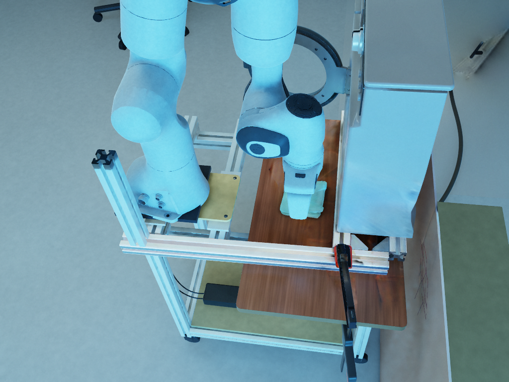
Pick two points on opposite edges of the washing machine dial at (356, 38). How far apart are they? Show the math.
Real size ~ 4.0 cm
Opposite edges: (356, 51), (357, 29)
Apparent size = sqrt((357 - 356)**2 + (51 - 29)**2) = 22 px
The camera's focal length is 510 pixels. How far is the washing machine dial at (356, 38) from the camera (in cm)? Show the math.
Distance from the camera = focal length * real size / apparent size = 510 * 4.0 / 22 = 92.7 cm
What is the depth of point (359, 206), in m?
1.09
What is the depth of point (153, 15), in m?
0.81
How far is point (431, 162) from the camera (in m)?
1.14
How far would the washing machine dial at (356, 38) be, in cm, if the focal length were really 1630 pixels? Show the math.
Distance from the camera = focal length * real size / apparent size = 1630 * 4.0 / 22 = 296.4 cm
